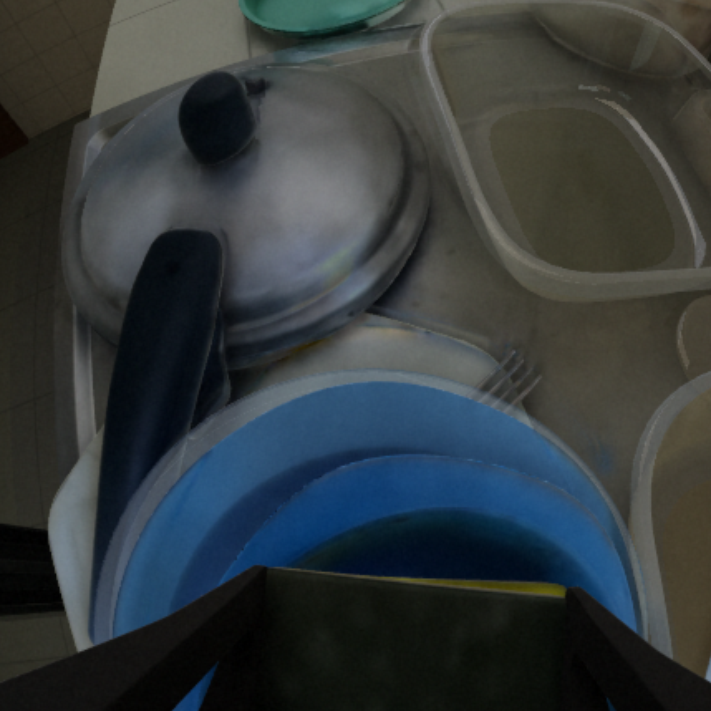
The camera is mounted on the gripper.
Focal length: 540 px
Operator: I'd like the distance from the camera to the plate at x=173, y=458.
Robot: 19 cm.
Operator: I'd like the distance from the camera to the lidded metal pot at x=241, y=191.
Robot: 28 cm.
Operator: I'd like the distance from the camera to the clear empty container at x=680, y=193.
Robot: 30 cm.
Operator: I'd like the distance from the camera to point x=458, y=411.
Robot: 20 cm.
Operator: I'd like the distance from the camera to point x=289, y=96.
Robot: 31 cm.
